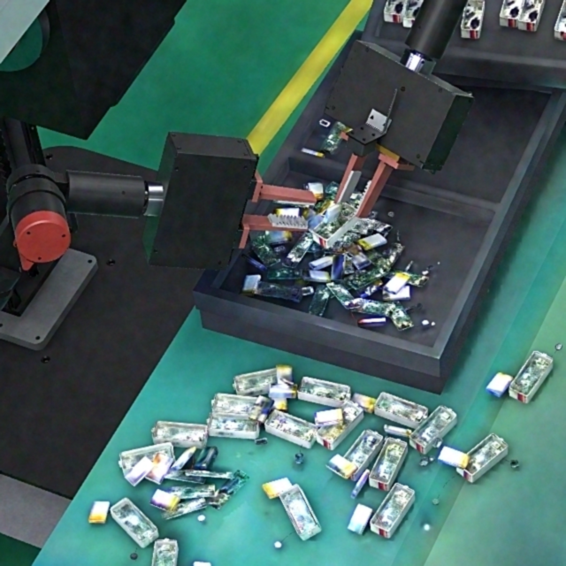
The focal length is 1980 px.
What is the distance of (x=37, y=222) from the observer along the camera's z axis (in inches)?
76.65

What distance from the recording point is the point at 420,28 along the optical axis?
209.2cm

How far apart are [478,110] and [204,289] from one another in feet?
1.41

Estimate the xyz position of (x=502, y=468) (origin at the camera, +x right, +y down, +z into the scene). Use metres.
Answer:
(0.236, 0.199, 2.129)

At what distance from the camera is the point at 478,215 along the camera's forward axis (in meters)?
2.29

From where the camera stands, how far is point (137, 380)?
2671 millimetres

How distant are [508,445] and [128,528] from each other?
1.375 ft

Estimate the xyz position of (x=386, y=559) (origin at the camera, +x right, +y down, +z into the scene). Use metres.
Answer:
(0.108, 0.288, 2.062)

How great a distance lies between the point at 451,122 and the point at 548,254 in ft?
0.95

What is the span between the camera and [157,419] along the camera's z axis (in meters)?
2.20

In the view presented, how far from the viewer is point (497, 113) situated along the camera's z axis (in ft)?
7.88

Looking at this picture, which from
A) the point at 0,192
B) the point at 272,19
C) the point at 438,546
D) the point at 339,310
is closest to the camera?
the point at 438,546

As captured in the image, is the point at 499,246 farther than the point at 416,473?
Yes

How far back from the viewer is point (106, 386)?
2669 mm

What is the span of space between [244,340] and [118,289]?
0.55 metres

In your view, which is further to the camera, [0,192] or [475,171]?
[0,192]

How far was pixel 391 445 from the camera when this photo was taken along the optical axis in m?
2.14
